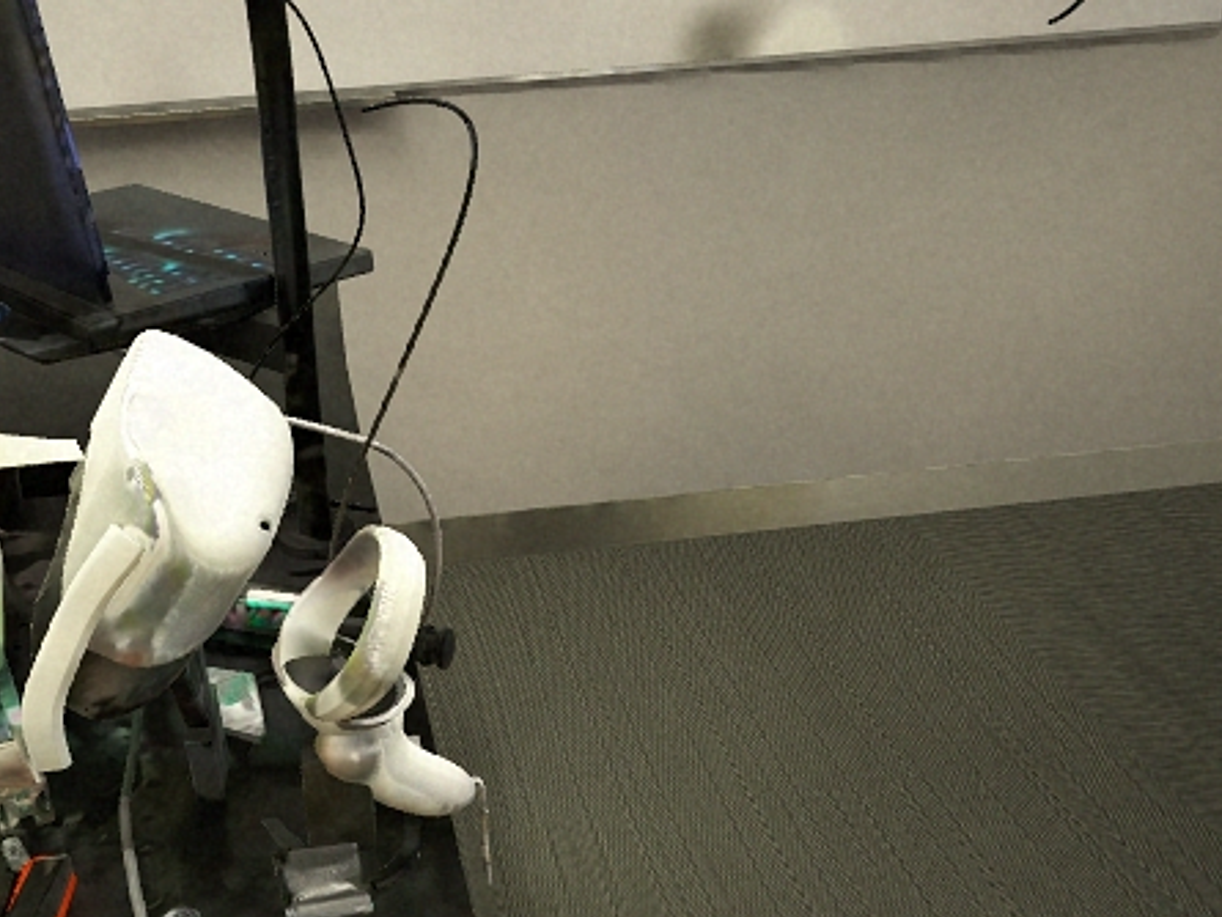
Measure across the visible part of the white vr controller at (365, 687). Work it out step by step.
Real size ≈ 12.4 cm
Edges: (336, 557), (392, 806)
Apparent size = √((392 − 336)² + (806 − 557)²) = 255 px
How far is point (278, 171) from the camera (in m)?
0.826
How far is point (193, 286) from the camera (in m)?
0.885
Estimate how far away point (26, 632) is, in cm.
83.6
